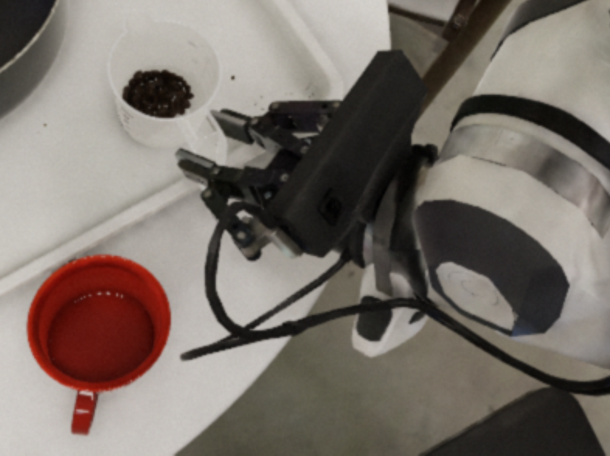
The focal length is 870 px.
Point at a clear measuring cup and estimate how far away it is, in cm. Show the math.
Location: (163, 48)
Endpoints: (156, 147), (189, 24)
Apparent size = √((189 - 156)² + (147 - 24)²) = 127 px
Real size ≈ 10.2 cm
Distance = focal length × real size / apparent size = 870 × 10.2 / 127 = 69.9 cm
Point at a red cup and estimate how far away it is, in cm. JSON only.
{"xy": [92, 332], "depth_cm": 65.2}
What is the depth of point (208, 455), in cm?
134.6
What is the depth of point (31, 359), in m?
0.635
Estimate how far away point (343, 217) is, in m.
0.495
